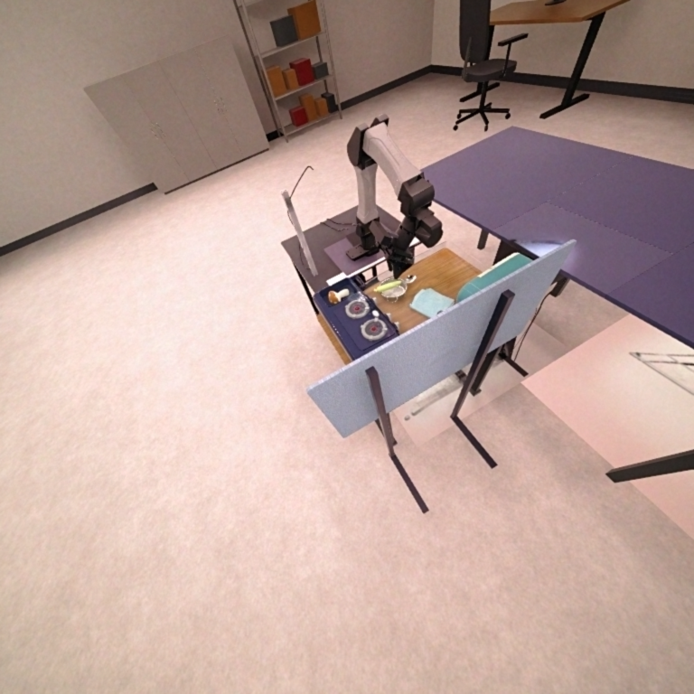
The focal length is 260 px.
ok so the spot at pixel (460, 670) and the spot at pixel (301, 351), which one is further away from the camera in this shot Answer: The spot at pixel (301, 351).
So which is further, the spot at pixel (186, 350) or the spot at pixel (577, 341)? Answer: The spot at pixel (186, 350).
Answer this for the image: the spot at pixel (105, 583) closer to the camera than the spot at pixel (677, 669)? Reply YES or NO. Answer: NO.
I'm wondering how far the spot at pixel (677, 669) is from the spot at pixel (267, 480). Answer: Around 1.55 m.
What distance is the spot at pixel (267, 480) from the camera at? Answer: Around 1.33 m.
